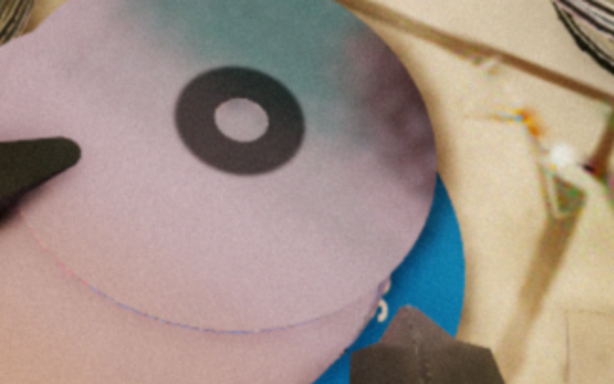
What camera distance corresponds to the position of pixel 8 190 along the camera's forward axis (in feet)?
0.451

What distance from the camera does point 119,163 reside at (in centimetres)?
15.1

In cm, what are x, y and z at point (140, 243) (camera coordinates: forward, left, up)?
(14.3, 4.0, -1.2)

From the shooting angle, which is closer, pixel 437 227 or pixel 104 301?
pixel 104 301

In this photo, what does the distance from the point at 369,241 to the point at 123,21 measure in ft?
0.310

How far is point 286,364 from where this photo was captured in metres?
0.139

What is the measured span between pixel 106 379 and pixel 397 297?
7.5 cm

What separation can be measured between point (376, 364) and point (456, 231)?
8.7cm

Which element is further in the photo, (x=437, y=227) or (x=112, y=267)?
(x=437, y=227)

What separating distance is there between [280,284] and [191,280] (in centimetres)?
2.2

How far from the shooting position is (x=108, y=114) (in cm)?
15.7

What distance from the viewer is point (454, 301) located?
0.533ft

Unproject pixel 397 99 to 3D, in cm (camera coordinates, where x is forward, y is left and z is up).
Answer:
(18.3, -2.9, 2.9)

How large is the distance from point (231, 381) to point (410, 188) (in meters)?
0.073

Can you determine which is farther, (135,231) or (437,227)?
(437,227)

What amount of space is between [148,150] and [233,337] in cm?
5.3

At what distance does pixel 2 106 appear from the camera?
0.496 ft

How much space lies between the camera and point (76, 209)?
143 millimetres

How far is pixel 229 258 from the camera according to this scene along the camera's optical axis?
0.147 metres

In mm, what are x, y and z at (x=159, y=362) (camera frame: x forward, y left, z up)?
(133, 33, -38)

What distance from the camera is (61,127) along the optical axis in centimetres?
15.2
